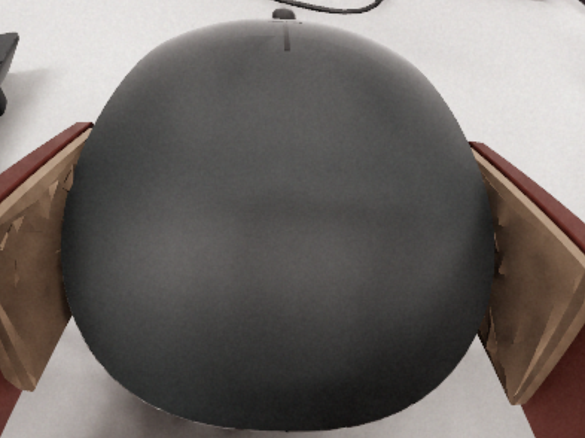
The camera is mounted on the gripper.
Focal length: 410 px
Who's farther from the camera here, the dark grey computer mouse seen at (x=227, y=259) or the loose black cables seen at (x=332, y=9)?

The loose black cables

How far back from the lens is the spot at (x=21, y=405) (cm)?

7.6 cm

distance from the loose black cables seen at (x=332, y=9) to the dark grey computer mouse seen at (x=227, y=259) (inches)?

7.0 in

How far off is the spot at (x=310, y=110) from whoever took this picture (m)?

0.054 m

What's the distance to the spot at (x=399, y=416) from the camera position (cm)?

8.4 cm

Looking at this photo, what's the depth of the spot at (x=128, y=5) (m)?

0.184 m

